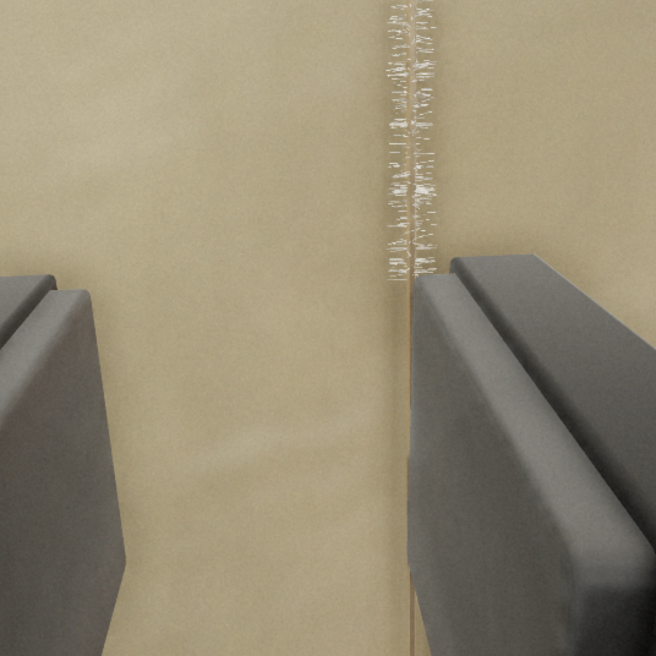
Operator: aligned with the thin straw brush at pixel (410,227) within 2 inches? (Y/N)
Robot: Y
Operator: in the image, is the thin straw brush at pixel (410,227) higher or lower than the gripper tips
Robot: higher
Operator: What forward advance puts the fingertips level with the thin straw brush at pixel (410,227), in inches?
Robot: about 1.2 inches
